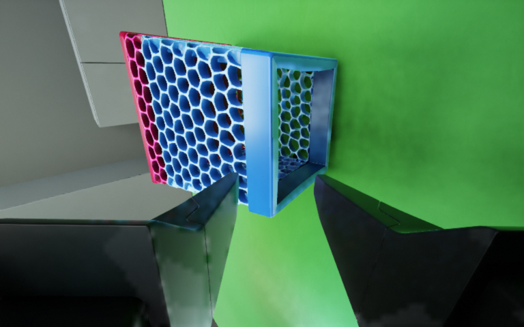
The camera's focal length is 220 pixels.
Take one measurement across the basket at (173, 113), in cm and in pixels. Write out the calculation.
True size ≈ 17.3 cm
Edges: (137, 116), (330, 140)
Size in pixels = sqrt((330 - 137)^2 + (140 - 116)^2) = 194 px
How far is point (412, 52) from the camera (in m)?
0.136
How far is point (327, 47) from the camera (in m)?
0.179
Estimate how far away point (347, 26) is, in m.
0.162
